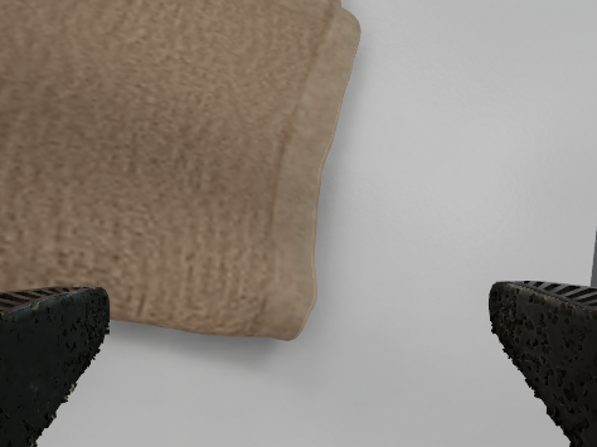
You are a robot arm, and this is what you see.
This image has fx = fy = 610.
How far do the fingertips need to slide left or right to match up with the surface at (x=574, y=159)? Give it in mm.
140 to the right
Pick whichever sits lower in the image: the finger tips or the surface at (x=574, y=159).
the finger tips
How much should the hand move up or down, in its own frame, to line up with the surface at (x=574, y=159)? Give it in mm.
20 up
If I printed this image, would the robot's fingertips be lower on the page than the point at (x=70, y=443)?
no
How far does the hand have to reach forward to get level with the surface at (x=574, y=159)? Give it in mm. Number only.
158
